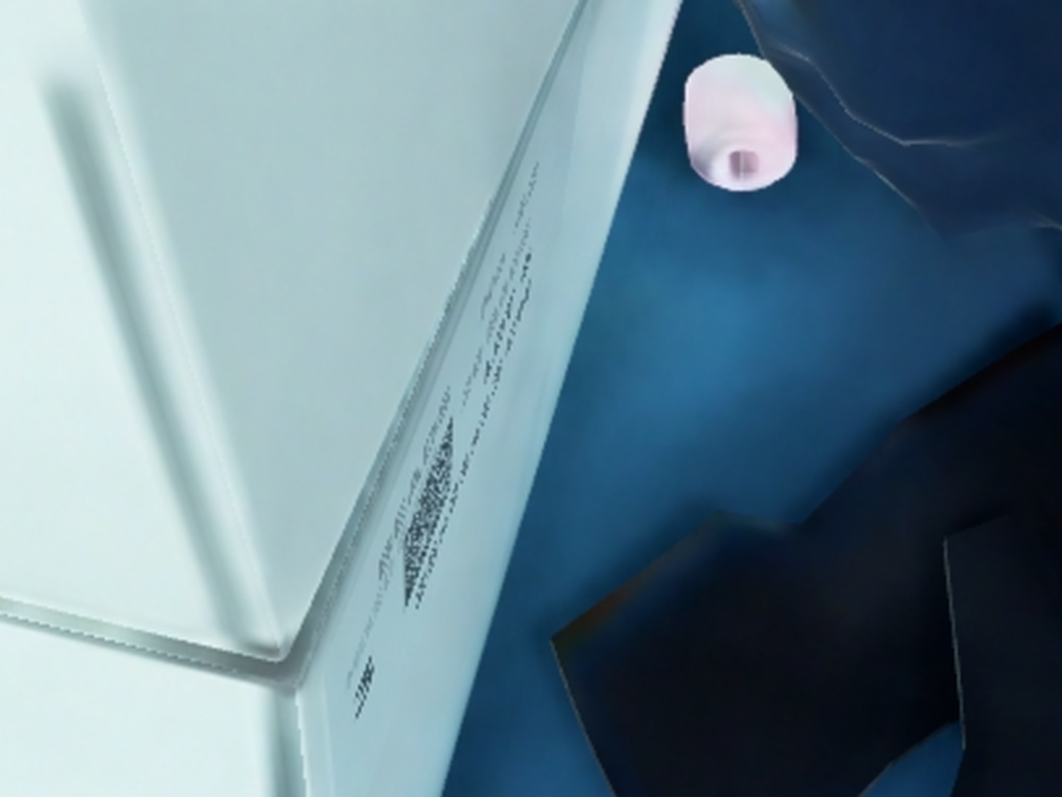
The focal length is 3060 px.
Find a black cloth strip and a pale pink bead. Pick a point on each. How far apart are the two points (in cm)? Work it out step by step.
Black cloth strip: at (833, 646), depth ~ 41.3 cm
Pale pink bead: at (728, 97), depth ~ 43.4 cm
Difference across the image ~ 8.0 cm
Depth difference = 43.4 - 41.3 = 2.1 cm
Total distance = sqrt(difference across the image**2 + depth difference**2) = sqrt(8.0**2 + 2.1**2) = 8.3 cm
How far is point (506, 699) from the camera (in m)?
0.413
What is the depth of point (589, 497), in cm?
42.6
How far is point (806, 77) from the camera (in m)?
0.431
